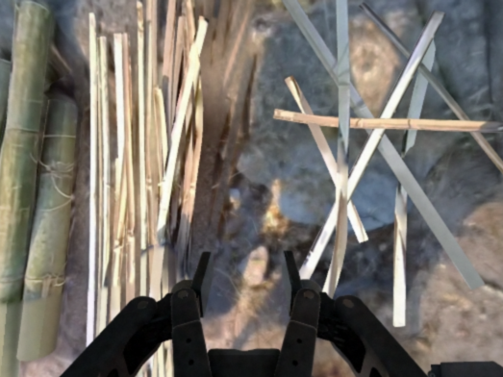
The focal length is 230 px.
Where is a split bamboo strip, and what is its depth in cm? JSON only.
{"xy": [485, 128], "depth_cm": 48.2}
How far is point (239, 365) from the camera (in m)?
0.090
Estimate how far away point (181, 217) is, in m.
0.610
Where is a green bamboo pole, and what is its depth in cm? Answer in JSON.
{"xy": [23, 67], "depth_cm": 58.1}
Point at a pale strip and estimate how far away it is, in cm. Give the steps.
Position in the image: (343, 62)
Edges: (333, 296), (347, 4)
Size in pixels = √((347 − 333)² + (296 − 4)²) = 292 px
Physical size ≈ 69.0 cm
Depth = focal length × physical size ÷ size in pixels = 230 × 69.0 ÷ 292 = 54.3 cm
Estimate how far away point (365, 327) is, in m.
0.101
